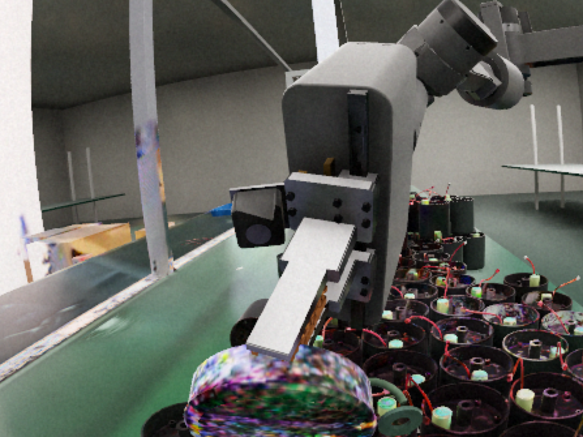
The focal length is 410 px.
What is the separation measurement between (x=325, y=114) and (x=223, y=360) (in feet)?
0.332

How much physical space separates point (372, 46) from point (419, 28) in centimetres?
14.4

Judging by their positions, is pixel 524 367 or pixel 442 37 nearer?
pixel 442 37

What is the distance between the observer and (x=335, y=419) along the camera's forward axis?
0.426 ft

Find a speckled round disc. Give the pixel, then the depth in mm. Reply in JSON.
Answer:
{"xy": [252, 424], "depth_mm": 133}

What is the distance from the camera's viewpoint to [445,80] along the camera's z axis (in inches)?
12.16

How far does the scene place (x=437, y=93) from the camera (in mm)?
326

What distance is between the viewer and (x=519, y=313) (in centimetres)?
46.9

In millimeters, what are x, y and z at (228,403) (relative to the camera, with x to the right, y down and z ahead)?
(-21, 62, 125)

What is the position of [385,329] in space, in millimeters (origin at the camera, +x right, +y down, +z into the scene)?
(116, 136, 478)

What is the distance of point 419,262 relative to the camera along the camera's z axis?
0.741 meters

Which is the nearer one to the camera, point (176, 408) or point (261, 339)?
point (261, 339)

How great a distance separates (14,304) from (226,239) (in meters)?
0.840

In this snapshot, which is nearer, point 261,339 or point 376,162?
point 261,339

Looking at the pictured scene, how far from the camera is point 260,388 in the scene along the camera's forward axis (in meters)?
0.120

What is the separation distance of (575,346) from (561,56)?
0.389 metres

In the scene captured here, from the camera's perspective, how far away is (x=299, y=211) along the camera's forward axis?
17.5 cm

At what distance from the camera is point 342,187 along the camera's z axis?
159 millimetres
